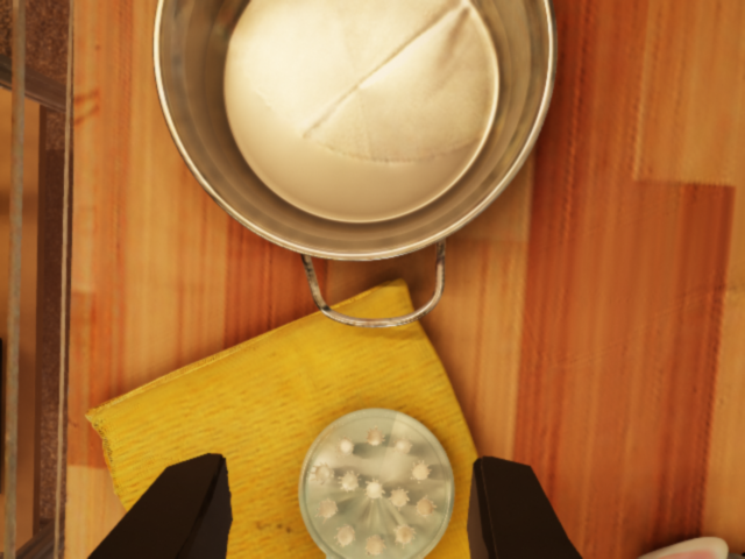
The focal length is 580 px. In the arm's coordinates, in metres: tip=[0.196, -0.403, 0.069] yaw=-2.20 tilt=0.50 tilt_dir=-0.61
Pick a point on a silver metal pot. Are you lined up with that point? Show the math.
Silver metal pot: at (281, 119)
Spot straight below the gripper: (359, 431)
Gap right in the image ~ -0.023 m
Gap up in the image ~ 0.086 m
Image right, in the arm's axes = (cos(yaw), sin(yaw)) = (cos(-2.20), sin(-2.20)) = (-0.589, -0.808)
Image up, in the arm's axes = (-sin(yaw), cos(yaw)) = (0.808, -0.589)
Move = gap right * image right + gap up * image up = -0.023 * (-0.589, -0.808) + 0.086 * (0.808, -0.589) = (0.083, -0.032) m
New position = tip + move = (0.196, -0.403) + (0.083, -0.032) = (0.279, -0.435) m
Distance to move = sqrt(0.083**2 + (-0.032)**2) = 0.089 m
Lined up (within 0.02 m)? 0.089 >= 0.02, so no
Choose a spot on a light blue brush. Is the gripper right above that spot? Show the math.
Light blue brush: at (377, 506)
Spot straight below the gripper: (359, 431)
Gap right in the image ~ 0.005 m
Gap up in the image ~ -0.017 m
Image right, in the arm's axes = (cos(yaw), sin(yaw)) = (cos(-2.20), sin(-2.20)) = (-0.589, -0.808)
Image up, in the arm's axes = (-sin(yaw), cos(yaw)) = (0.808, -0.589)
Move = gap right * image right + gap up * image up = 0.005 * (-0.589, -0.808) + (-0.017) * (0.808, -0.589) = (-0.017, 0.006) m
New position = tip + move = (0.196, -0.403) + (-0.017, 0.006) = (0.179, -0.397) m
Distance to move = sqrt((-0.017)**2 + 0.006**2) = 0.018 m
Lined up (within 0.02 m)? 0.018 < 0.02, so yes
